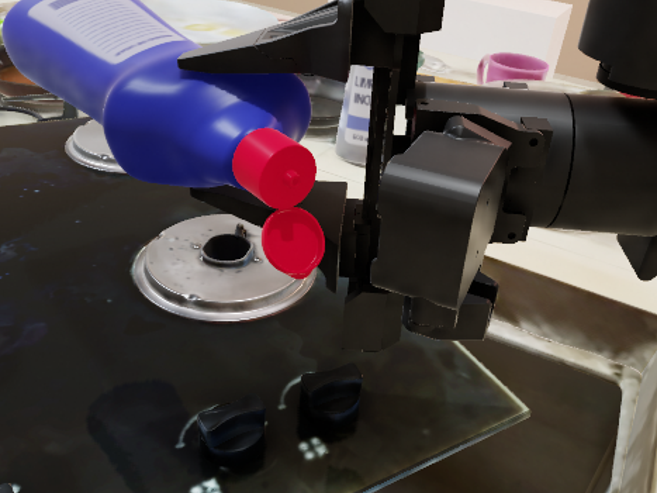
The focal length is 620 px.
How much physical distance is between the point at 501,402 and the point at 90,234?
339mm

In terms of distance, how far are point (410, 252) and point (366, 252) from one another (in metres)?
0.08

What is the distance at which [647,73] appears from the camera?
0.21m

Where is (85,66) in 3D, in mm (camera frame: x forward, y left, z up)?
(297, 114, 84)

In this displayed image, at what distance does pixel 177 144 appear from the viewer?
24.7cm

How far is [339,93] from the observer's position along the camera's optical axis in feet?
3.11

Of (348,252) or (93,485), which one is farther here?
(93,485)

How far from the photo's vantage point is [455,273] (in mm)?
196

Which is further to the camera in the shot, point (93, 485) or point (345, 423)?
point (345, 423)

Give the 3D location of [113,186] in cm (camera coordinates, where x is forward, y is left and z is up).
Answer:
(57.2, 19.5, 5.4)

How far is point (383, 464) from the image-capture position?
1.092 feet

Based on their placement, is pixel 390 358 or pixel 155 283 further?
pixel 155 283

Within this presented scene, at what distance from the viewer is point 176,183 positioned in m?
0.27

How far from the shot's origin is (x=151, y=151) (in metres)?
0.26

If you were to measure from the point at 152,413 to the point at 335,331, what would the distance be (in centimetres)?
13.1

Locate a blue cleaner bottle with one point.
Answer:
(100, 40)

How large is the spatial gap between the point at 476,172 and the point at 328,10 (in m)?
0.11

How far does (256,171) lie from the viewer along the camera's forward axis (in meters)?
0.23
